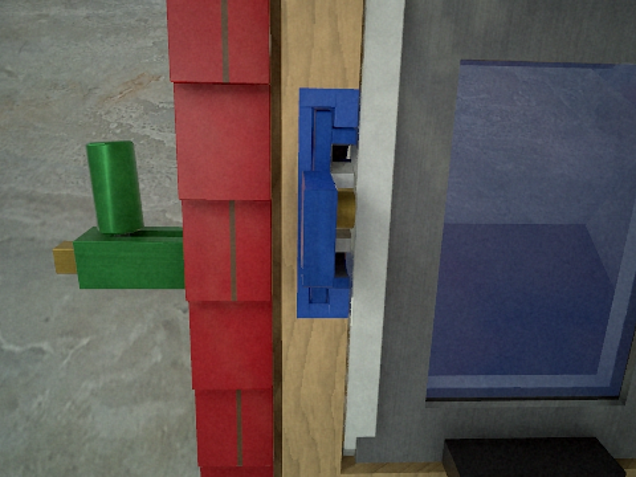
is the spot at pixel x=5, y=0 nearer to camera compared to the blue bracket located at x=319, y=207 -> No.
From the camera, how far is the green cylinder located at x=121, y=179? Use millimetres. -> Around 154 mm.
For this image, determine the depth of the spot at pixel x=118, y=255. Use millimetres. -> Around 156 mm.
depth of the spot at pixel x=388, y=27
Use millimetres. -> Around 109 mm.
